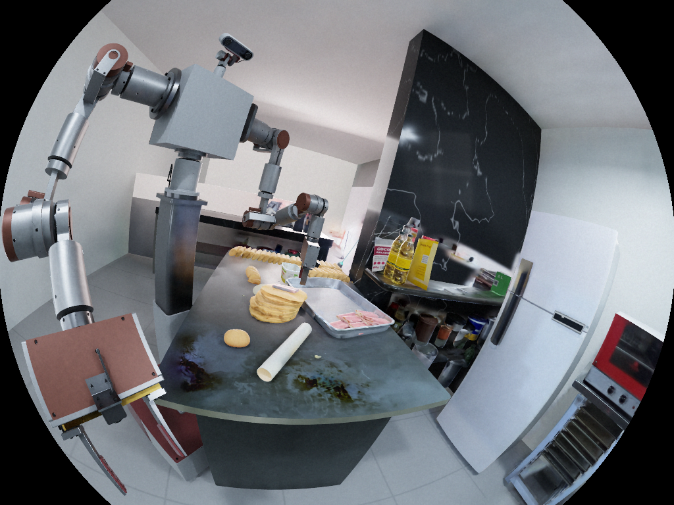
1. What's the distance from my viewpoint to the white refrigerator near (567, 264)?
80.9 cm.
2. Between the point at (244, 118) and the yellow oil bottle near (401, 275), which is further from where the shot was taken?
The yellow oil bottle near (401, 275).
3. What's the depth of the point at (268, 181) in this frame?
95.2 cm.
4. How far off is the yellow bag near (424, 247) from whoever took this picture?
121.6 cm.
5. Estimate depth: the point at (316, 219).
85.1 cm.
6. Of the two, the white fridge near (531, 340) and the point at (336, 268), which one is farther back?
The point at (336, 268).
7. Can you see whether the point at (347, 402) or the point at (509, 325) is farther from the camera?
The point at (509, 325).
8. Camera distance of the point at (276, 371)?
50.4 cm.
